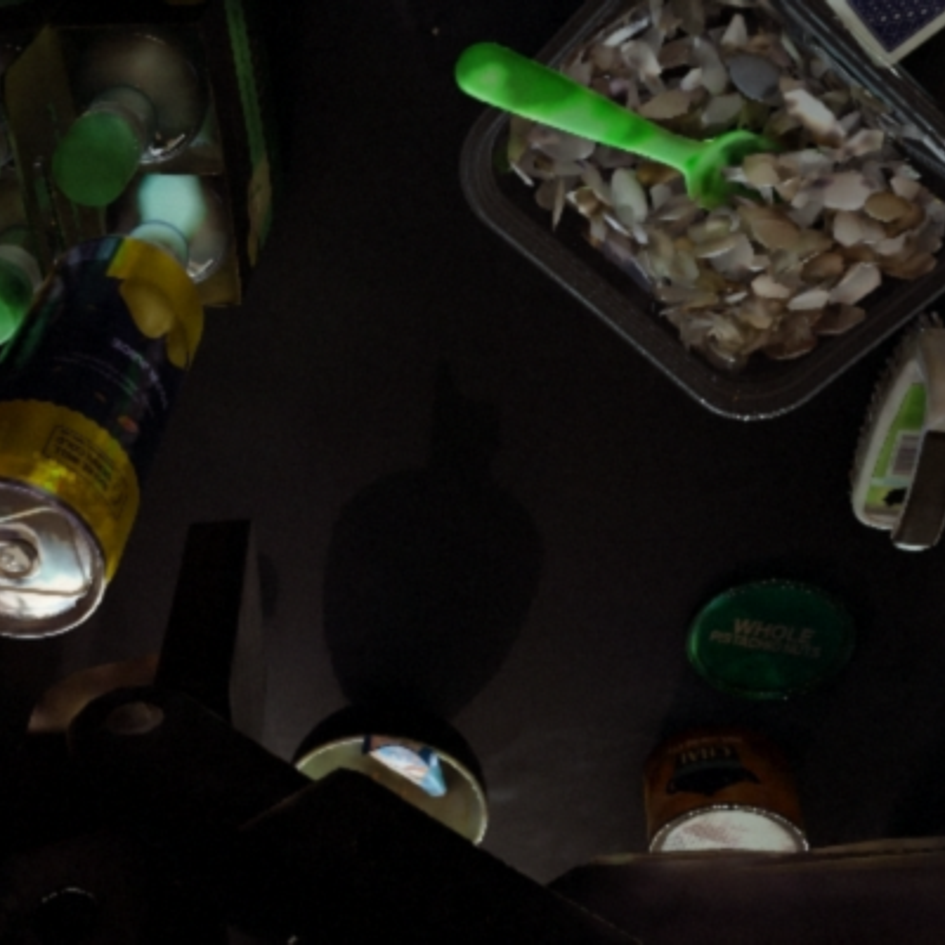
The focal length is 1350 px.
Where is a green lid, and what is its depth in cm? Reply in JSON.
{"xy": [745, 650], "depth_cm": 73.5}
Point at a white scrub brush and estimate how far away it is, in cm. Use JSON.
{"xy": [906, 442], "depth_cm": 62.2}
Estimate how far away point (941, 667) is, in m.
0.73
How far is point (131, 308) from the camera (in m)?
0.42
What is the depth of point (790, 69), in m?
0.53
